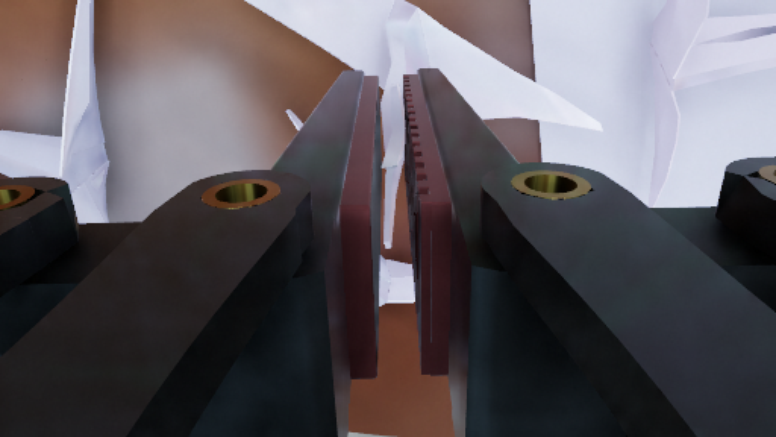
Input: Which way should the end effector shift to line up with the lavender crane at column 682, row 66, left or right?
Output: Right.
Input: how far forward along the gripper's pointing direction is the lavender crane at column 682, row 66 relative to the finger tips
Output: Approx. 58 mm.
